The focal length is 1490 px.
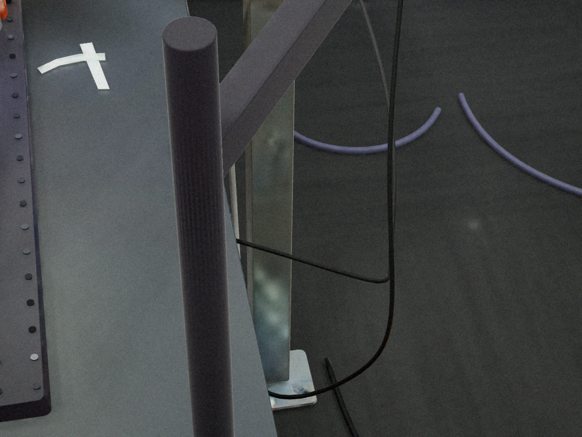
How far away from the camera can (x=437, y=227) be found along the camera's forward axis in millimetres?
2121

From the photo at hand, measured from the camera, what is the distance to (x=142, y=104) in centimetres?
121.6

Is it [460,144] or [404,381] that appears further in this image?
[460,144]

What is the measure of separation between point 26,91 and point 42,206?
0.398 ft

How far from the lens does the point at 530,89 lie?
2.33 metres

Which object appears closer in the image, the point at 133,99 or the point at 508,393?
the point at 133,99

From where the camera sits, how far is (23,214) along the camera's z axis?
1.11 metres

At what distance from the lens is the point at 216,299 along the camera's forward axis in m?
0.76

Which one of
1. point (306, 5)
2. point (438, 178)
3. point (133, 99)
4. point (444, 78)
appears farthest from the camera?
point (444, 78)

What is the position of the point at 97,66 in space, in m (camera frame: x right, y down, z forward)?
(-0.161, -0.127, 1.247)

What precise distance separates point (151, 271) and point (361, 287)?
976 millimetres

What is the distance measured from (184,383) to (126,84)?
0.32 metres

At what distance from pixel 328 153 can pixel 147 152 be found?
106.5 cm

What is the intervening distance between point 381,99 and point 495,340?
19.72 inches

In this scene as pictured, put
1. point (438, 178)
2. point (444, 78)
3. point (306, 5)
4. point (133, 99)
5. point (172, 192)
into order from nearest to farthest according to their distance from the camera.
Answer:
1. point (306, 5)
2. point (172, 192)
3. point (133, 99)
4. point (438, 178)
5. point (444, 78)

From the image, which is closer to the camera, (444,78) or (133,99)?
(133,99)

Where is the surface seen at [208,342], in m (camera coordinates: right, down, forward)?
(-0.043, 0.065, 0.778)

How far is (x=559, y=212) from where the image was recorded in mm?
2141

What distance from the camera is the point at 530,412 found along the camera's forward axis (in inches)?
74.55

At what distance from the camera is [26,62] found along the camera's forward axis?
49.36 inches

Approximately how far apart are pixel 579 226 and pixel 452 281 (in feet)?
0.71

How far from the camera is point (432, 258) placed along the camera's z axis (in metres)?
2.08

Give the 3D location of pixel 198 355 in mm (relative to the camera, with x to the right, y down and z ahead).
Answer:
(-49, 72, 786)
